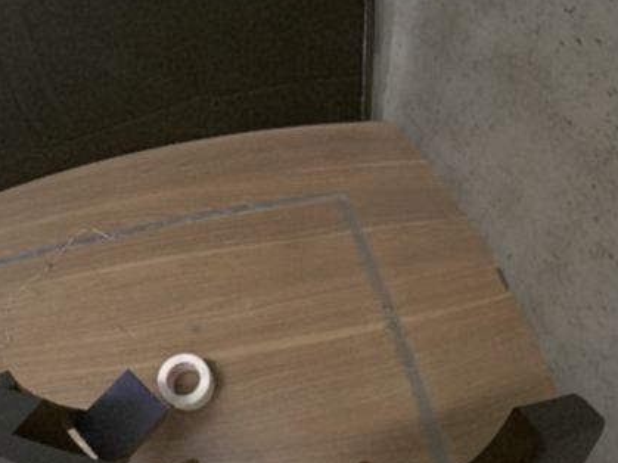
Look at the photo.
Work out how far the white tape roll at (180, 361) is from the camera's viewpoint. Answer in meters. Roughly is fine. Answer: 0.37
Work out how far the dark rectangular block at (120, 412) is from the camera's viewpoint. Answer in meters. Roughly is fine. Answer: 0.27
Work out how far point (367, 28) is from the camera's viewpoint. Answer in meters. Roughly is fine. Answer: 0.67
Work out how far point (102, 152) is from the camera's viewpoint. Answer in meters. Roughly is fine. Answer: 0.68
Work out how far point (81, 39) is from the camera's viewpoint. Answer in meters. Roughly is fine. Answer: 0.49
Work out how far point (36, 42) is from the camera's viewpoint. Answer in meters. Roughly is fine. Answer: 0.44
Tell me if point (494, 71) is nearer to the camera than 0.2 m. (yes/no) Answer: no
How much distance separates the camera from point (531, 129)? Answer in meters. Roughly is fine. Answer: 0.41
